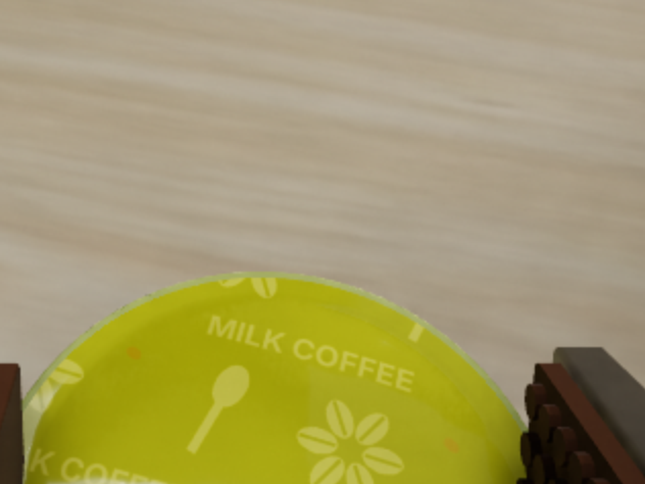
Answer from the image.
dist the point at (462, 301) to the point at (21, 456) (mm)? Leave out the unit.
=> 103
I want to know how far the point at (290, 158) is from the camera. Use mm. Leave out the unit.
=> 199
how far away is the point at (635, 401) from the point at (380, 101)
Use mm. Leave out the unit.
=> 115
Depth comparison between the point at (462, 301) and the point at (635, 401): which is farther?
=> point at (462, 301)
